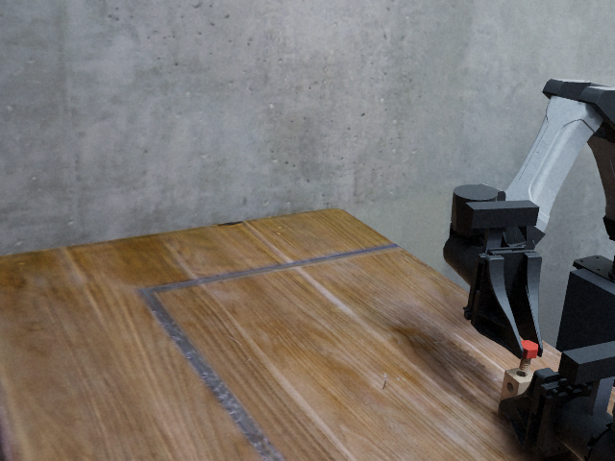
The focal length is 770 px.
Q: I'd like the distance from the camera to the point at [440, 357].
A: About 1.07 meters.
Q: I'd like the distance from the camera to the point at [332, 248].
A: About 1.42 meters.
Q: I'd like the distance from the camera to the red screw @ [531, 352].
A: About 0.90 meters.
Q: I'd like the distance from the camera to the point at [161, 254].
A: About 1.36 meters.
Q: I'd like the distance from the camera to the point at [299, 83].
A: About 1.48 meters.
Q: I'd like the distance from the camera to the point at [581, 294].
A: About 1.35 meters.
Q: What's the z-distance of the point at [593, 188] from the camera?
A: About 1.93 meters.
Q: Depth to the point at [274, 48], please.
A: About 1.44 meters.
